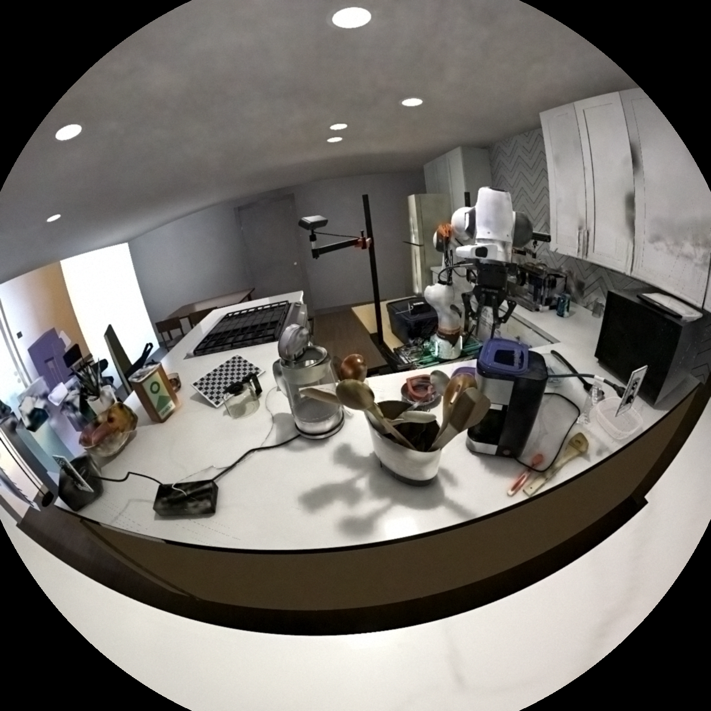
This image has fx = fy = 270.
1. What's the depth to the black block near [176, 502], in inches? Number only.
20.7
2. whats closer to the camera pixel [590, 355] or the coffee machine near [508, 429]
coffee machine near [508, 429]
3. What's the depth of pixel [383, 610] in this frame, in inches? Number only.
34.1
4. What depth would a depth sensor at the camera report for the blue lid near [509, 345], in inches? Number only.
23.7
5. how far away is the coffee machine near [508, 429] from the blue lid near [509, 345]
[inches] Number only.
8.2
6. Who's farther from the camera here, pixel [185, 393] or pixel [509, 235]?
pixel [185, 393]
